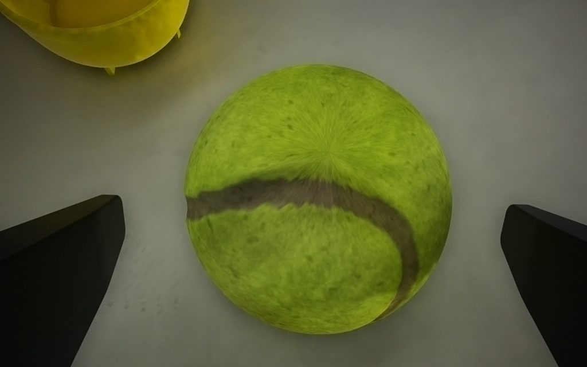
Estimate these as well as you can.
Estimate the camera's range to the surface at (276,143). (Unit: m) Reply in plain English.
About 0.091 metres from the camera.

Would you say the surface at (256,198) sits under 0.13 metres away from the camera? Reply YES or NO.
YES

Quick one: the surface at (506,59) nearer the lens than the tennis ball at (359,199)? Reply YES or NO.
NO

